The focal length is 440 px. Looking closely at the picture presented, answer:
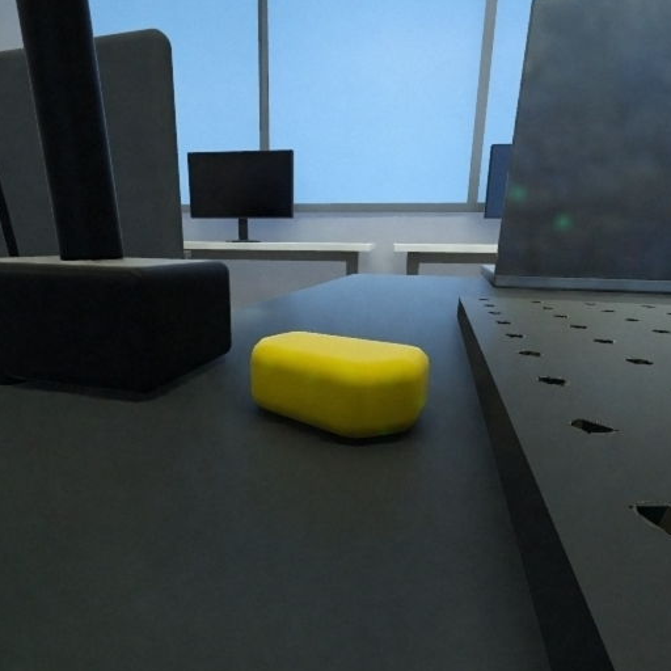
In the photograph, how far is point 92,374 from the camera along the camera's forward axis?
10.9 centimetres

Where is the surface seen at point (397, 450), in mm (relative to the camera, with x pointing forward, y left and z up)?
(87, -12, -23)

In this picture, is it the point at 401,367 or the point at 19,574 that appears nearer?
the point at 19,574

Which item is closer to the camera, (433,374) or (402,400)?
(402,400)

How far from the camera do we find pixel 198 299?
0.418 feet

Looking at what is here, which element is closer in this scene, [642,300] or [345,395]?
[345,395]

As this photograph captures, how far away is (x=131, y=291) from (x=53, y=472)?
4.5cm

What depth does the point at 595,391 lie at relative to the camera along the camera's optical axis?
91mm

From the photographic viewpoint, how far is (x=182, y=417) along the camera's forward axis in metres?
0.100

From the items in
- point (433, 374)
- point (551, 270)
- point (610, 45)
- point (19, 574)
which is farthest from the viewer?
point (551, 270)

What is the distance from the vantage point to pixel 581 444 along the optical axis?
2.57 inches

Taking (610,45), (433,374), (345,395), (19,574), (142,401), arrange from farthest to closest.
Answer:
(610,45), (433,374), (142,401), (345,395), (19,574)

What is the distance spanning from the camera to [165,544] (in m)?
0.057

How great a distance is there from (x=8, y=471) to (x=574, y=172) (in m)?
0.425

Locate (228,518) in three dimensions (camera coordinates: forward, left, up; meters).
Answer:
(0.063, 0.016, -0.027)

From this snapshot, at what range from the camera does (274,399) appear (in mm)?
98

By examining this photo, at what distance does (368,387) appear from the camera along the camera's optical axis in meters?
0.086

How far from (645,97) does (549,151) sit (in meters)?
0.067

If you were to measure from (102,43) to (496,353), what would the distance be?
2.219 feet

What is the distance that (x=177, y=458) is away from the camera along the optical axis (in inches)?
3.17

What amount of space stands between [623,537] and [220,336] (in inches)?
4.74

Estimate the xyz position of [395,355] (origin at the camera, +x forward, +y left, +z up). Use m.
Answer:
(0.095, -0.013, -0.005)

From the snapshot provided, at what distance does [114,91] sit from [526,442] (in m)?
0.685
